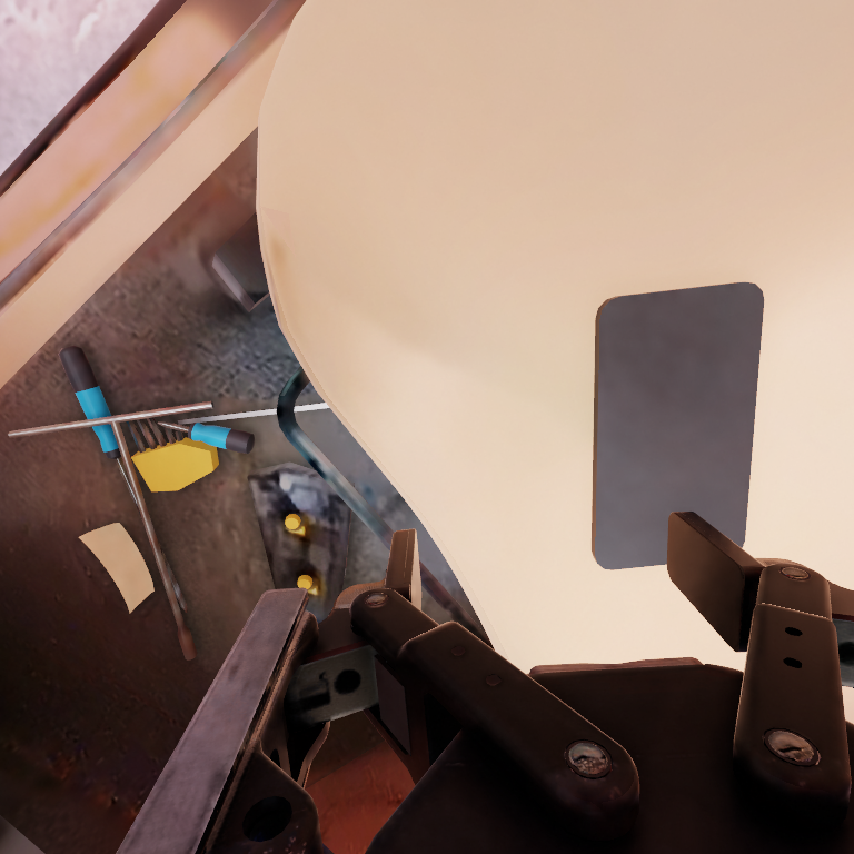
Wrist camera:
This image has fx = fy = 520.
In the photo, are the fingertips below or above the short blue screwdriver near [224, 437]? below
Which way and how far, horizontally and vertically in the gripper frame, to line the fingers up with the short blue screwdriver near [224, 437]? 22.6 centimetres left, 4.2 centimetres down
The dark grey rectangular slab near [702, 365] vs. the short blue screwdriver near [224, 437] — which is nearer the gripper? the dark grey rectangular slab
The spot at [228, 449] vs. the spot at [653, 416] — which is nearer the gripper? the spot at [653, 416]
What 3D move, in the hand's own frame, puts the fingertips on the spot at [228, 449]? 22.5 centimetres left, 5.5 centimetres down, 31.1 centimetres forward
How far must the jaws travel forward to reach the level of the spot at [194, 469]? about 31.3 centimetres
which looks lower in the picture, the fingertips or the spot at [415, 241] the fingertips
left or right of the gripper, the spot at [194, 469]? left
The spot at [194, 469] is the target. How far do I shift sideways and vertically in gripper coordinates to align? 26.0 centimetres left, 7.5 centimetres down
